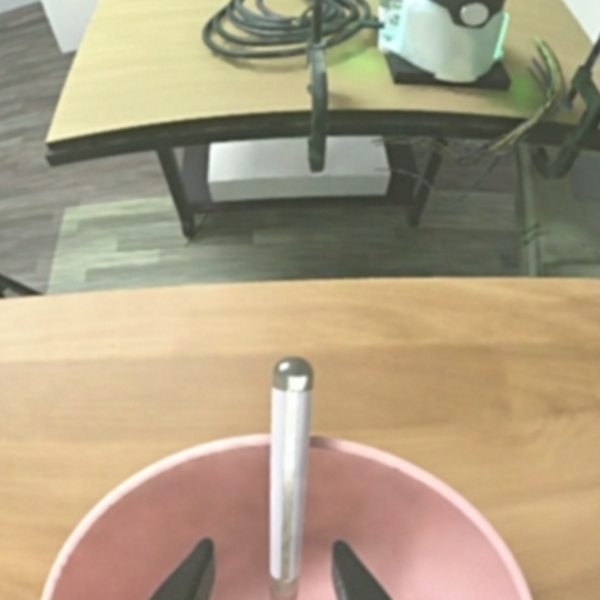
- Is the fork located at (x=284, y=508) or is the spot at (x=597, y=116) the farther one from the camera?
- the spot at (x=597, y=116)
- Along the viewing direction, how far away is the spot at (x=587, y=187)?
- 0.86 metres
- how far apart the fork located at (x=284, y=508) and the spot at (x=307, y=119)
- 0.52 metres
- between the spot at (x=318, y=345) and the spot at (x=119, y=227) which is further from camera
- the spot at (x=119, y=227)
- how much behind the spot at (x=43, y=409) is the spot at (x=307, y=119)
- 0.32 metres
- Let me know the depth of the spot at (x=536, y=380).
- 0.27 metres
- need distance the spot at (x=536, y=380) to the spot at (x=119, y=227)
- 1.36 metres
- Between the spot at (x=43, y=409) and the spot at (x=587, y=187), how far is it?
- 1.03 metres
